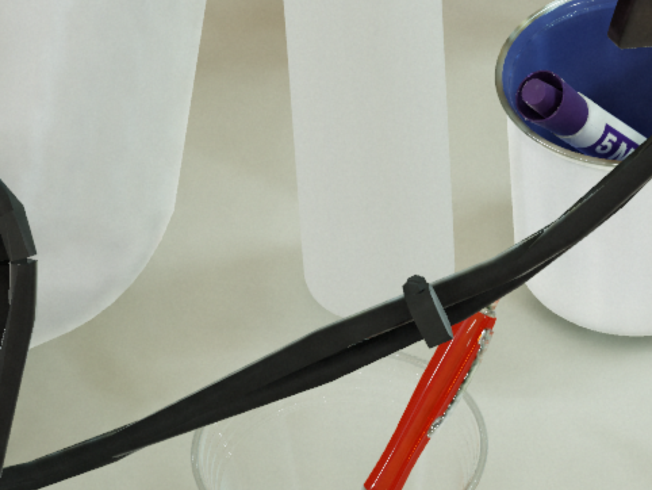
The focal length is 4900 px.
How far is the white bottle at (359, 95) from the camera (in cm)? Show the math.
Actual span ≈ 5.3 cm
Edge pixels: (290, 101), (446, 89)
Span in the image = √((446 - 290)² + (101 - 89)²) = 156 px
Distance = focal length × actual span / span in the image = 4900 × 5.3 / 156 = 166.5 cm
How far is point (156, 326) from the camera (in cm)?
171.8
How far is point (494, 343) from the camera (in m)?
1.71
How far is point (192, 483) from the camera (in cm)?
166.0
